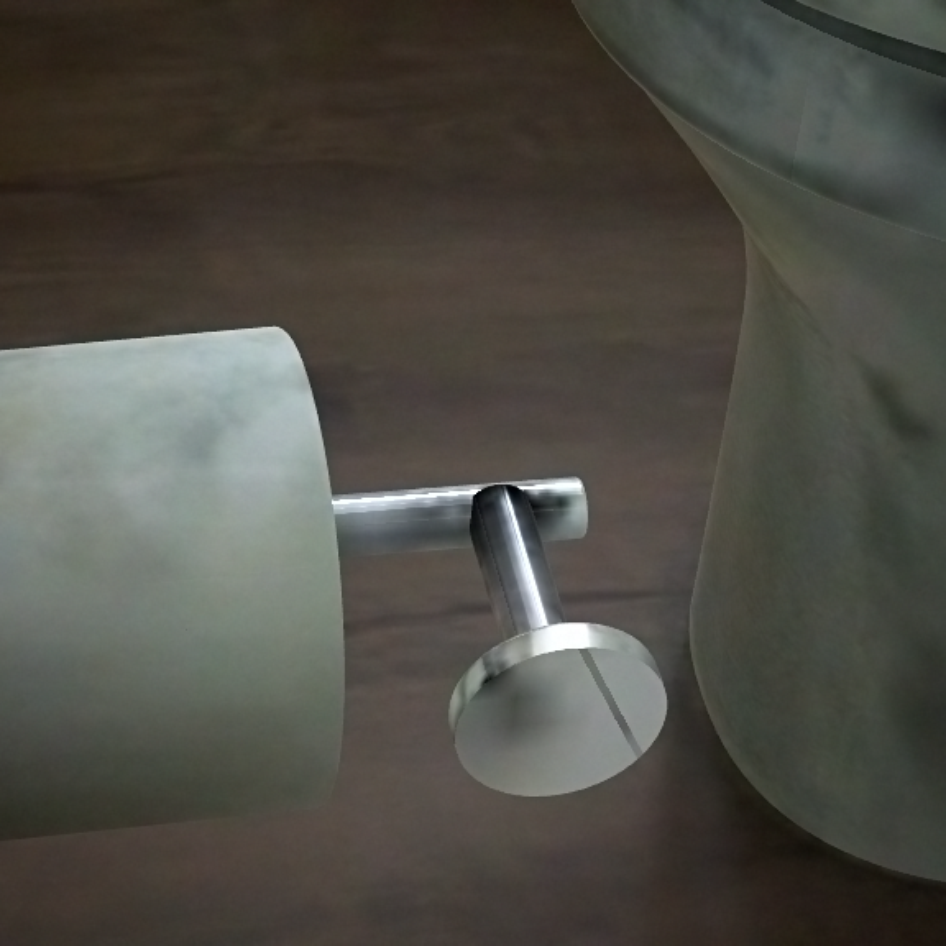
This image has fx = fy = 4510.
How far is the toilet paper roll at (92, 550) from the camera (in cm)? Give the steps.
Real span ≈ 11.3 cm
Edges: (72, 345), (120, 827)
Span in pixels = √((120 - 72)² + (827 - 345)²) = 484 px
Distance from the camera = focal length × real span / span in pixels = 4510 × 11.3 / 484 = 105.3 cm
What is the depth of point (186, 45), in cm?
199.6
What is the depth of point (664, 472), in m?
1.83
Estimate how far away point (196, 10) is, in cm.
201.4
